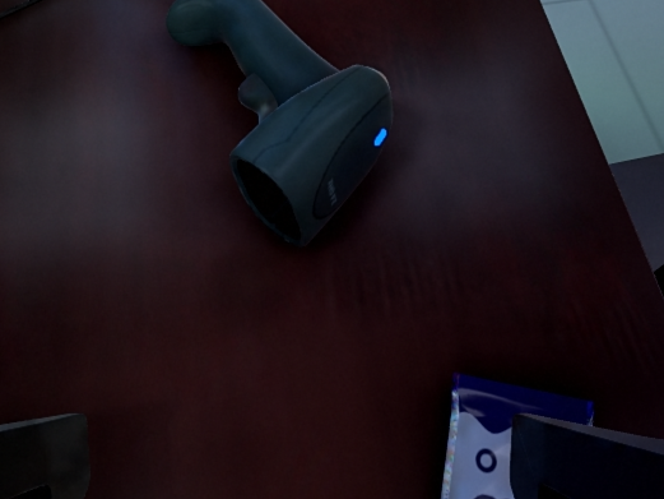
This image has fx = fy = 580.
### Need depth of the dark grey barcode scanner at (x=284, y=86) from the camera. Report lengths in cm. A rough figure will do. Number only.
28

### How far into the scene is the spot at (x=445, y=161), counting from the camera? Report lengths in cm. A rough figure will do. Number only.
31

### Quick one: depth of the spot at (x=275, y=148)? Report lengths in cm. A rough figure will do. Number only.
24

### Let me know whether the spot at (x=589, y=465) is farther from the camera than 10 cm.
no

### How far is the spot at (x=145, y=91) from me, looking through this camera? Report lengths in cm. A rough figure will do. Number only.
33

### Not the pixel distance, the real one: how far is the dark grey barcode scanner at (x=284, y=86) from the spot at (x=275, y=148)? Report lengths in cm. A rough figure will do. Number only.
6

### Checking: how far is the spot at (x=589, y=465) from the spot at (x=511, y=38)? Report lengths in cm. A rough figure will do. Number only.
32

